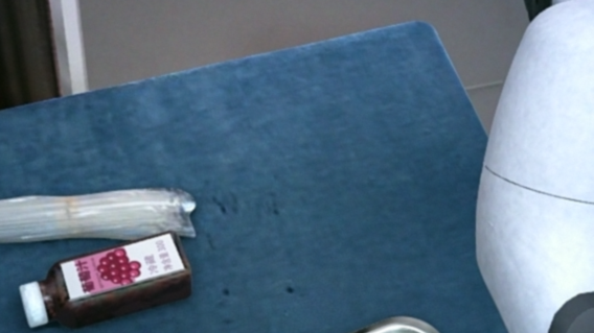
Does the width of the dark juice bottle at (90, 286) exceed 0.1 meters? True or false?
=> false
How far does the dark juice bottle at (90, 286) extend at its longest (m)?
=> 0.14 meters
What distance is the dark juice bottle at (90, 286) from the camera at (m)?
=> 1.32 meters
